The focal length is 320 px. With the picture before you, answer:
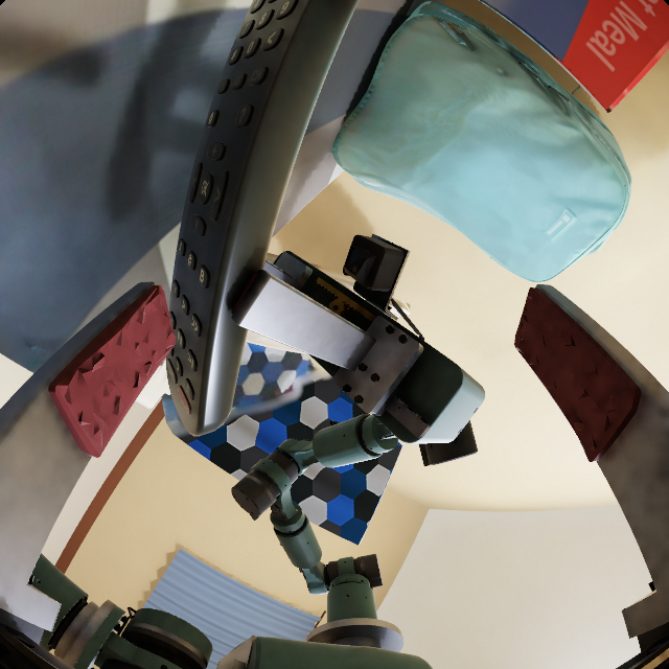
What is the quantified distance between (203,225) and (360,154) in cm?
38.8

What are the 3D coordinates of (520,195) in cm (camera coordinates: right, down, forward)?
(25.0, -18.7, 35.9)

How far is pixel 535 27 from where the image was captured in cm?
13.8

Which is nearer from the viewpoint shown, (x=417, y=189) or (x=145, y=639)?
(x=145, y=639)

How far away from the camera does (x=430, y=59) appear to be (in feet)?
0.855

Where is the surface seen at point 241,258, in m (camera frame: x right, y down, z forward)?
(-0.027, -0.022, 0.090)

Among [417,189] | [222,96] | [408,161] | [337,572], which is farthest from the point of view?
[337,572]

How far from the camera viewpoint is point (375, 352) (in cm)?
14.2

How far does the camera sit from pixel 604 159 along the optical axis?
0.273m

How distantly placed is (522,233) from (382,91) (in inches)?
10.84

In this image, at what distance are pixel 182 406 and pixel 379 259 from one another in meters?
0.116

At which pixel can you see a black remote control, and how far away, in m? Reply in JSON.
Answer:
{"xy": [246, 169], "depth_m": 0.076}

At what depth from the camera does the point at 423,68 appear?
272mm

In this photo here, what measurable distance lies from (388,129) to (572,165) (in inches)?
9.75

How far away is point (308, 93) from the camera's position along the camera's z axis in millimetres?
72

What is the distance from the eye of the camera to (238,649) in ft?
0.860

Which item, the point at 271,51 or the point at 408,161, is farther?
the point at 408,161

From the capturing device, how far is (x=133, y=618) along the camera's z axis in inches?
8.70
